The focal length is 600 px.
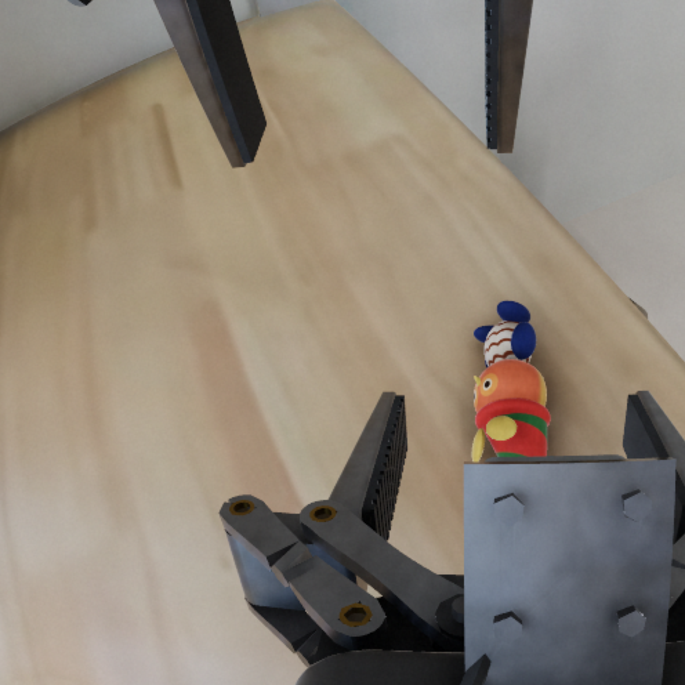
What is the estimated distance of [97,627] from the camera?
9.46 inches

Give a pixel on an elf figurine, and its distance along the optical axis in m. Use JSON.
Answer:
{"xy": [519, 421], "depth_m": 0.225}

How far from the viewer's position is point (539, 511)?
69mm

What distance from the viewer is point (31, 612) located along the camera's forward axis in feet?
0.818

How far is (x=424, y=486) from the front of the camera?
0.248 metres

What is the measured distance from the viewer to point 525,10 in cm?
12.2

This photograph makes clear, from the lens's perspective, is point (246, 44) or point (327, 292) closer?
point (327, 292)

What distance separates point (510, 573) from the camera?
69mm

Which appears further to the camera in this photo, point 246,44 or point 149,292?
point 246,44

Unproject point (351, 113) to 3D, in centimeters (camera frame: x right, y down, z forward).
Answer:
(0.2, -16.3, 40.7)

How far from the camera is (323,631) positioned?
10.1 centimetres

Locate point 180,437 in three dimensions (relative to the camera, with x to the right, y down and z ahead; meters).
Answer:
(-0.081, 0.046, 0.287)

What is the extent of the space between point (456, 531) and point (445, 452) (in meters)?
0.036

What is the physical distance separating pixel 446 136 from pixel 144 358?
0.773 feet

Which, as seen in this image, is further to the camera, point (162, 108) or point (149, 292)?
point (162, 108)

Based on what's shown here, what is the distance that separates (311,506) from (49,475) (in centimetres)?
22.1

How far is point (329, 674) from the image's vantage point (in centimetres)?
8.4

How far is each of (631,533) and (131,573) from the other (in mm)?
244
